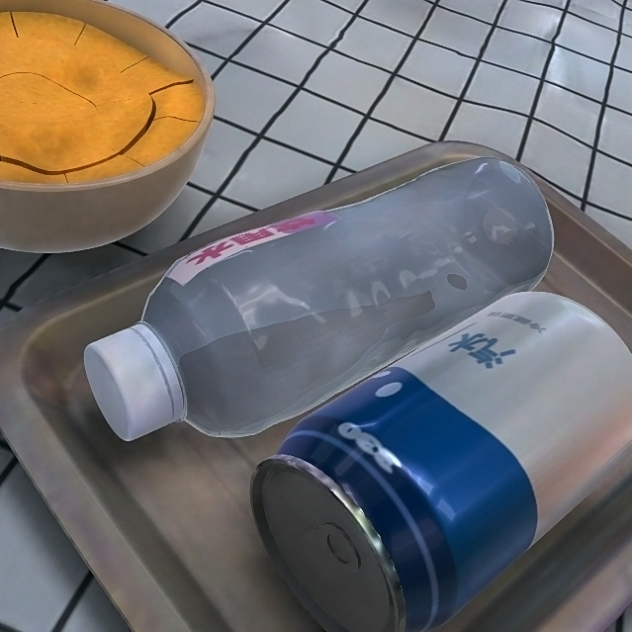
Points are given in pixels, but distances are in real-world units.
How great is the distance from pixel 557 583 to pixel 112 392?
14.0 cm

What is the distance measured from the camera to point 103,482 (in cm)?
23.7

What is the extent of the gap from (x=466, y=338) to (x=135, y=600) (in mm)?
112

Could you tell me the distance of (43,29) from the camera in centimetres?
31.8

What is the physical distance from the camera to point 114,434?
0.255m

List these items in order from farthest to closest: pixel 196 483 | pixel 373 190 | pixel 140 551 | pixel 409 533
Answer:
1. pixel 373 190
2. pixel 196 483
3. pixel 140 551
4. pixel 409 533

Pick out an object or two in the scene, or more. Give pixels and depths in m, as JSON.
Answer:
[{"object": "bowl", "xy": [86, 208], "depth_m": 0.257}, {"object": "translucent bottle", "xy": [402, 288], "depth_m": 0.258}]

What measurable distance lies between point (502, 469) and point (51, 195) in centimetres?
15.1

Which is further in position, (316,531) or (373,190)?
(373,190)

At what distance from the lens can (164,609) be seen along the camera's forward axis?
211mm

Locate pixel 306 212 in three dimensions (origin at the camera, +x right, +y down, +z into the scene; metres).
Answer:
(-0.004, -0.040, 0.324)

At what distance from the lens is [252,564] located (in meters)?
0.237

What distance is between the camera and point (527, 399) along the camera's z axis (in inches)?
8.47

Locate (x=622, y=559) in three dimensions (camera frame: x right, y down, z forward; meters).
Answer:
(0.092, 0.073, 0.248)

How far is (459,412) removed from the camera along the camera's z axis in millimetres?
207

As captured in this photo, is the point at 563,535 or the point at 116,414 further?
the point at 563,535

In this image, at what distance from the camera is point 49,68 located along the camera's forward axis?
30.7cm

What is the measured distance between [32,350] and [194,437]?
57mm
